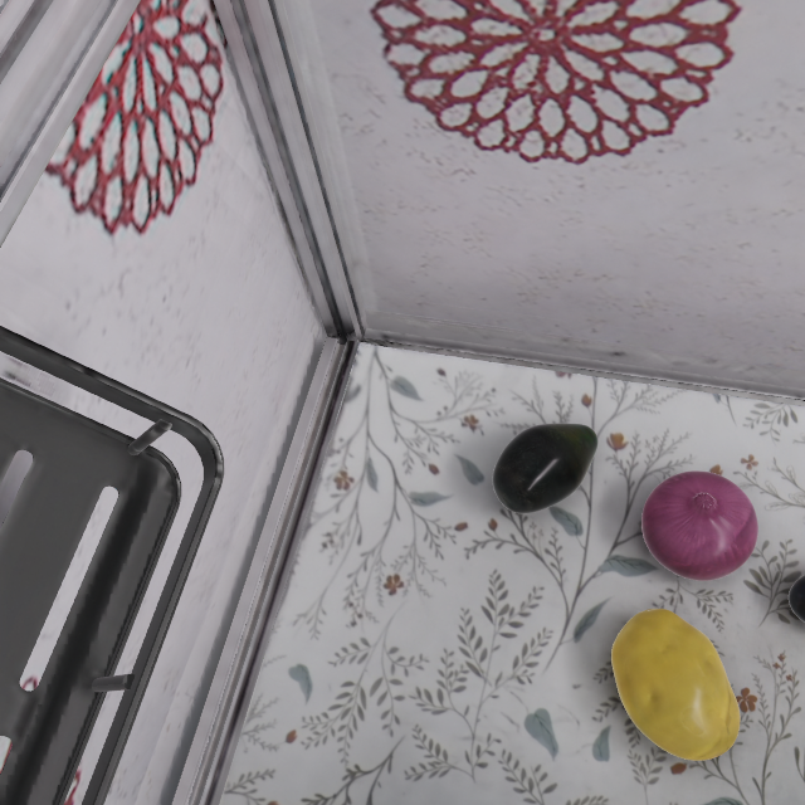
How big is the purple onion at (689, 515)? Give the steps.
True size ≈ 7.5 cm
Opposite edges: (658, 484), (740, 566)
Apparent size = sqrt((740 - 658)^2 + (566 - 484)^2) = 116 px
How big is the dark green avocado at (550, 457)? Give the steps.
True size ≈ 8.6 cm
Opposite edges: (503, 505), (583, 425)
Apparent size = sqrt((583 - 503)^2 + (505 - 425)^2) = 113 px
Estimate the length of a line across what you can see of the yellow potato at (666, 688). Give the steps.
True size ≈ 6.7 cm
Opposite edges: (624, 706), (723, 666)
Apparent size = sqrt((723 - 624)^2 + (706 - 666)^2) = 107 px
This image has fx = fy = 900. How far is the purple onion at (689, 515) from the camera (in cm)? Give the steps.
Depth = focal length * true size / apparent size = 900 * 7.5 / 116 = 58.2 cm
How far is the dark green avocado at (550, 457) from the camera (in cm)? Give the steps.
Depth = focal length * true size / apparent size = 900 * 8.6 / 113 = 68.5 cm
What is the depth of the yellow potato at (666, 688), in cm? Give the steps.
Depth = focal length * true size / apparent size = 900 * 6.7 / 107 = 56.4 cm
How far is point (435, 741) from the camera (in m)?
0.602
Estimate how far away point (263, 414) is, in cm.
71.0
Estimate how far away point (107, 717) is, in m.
0.550
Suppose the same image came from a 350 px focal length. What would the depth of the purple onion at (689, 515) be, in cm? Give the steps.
Depth = focal length * true size / apparent size = 350 * 7.5 / 116 = 22.6 cm
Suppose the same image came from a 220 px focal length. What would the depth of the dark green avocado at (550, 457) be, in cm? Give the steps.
Depth = focal length * true size / apparent size = 220 * 8.6 / 113 = 16.7 cm
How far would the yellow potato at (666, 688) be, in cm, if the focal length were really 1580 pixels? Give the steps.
Depth = focal length * true size / apparent size = 1580 * 6.7 / 107 = 98.9 cm
